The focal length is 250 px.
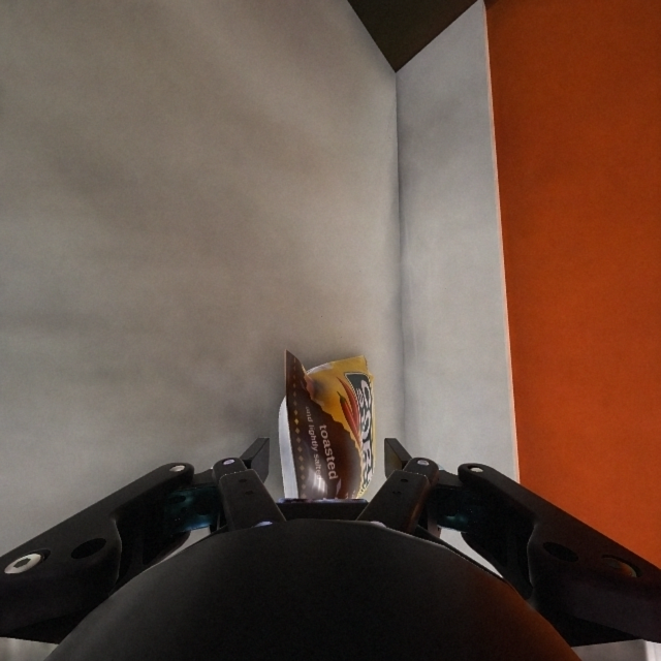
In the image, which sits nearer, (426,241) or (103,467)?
(103,467)

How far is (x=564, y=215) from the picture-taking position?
8.66 inches

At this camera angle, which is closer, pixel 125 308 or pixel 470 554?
pixel 125 308

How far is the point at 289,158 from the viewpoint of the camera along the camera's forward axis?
7.90 inches

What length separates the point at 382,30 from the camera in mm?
299

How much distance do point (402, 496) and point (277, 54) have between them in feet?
0.99

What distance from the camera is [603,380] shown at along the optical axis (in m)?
0.20

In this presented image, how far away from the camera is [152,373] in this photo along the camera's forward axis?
0.417ft

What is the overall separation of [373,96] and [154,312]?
34.6 cm

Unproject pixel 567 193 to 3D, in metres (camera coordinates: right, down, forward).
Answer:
(0.206, -0.119, 0.220)

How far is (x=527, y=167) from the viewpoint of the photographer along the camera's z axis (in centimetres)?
24.2

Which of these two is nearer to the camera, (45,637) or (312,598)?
(312,598)

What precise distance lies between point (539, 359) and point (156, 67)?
1.112 ft

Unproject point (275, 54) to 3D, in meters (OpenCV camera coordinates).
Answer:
(-0.043, -0.217, 0.198)

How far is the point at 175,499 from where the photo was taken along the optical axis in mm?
94

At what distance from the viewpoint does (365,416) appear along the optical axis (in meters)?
0.18

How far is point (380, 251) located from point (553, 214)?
0.15 meters
